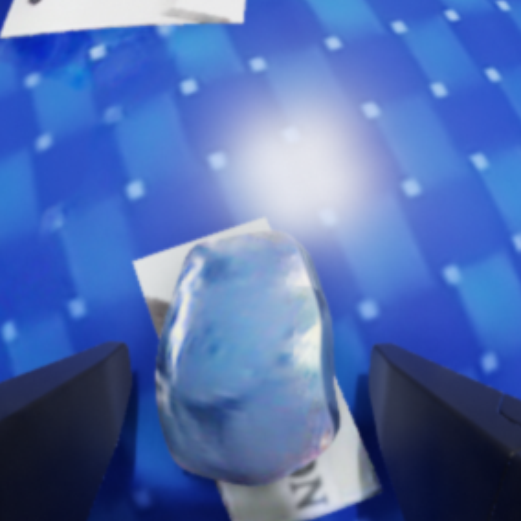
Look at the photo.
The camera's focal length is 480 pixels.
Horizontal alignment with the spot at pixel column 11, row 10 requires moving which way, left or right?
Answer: The answer is left.
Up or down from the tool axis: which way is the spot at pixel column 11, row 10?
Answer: You'd move up.
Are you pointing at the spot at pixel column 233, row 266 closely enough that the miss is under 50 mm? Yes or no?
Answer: Yes
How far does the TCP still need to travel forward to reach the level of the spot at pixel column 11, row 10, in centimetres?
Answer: Still 5.7 cm.
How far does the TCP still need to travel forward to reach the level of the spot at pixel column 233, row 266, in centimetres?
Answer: About 0.6 cm.
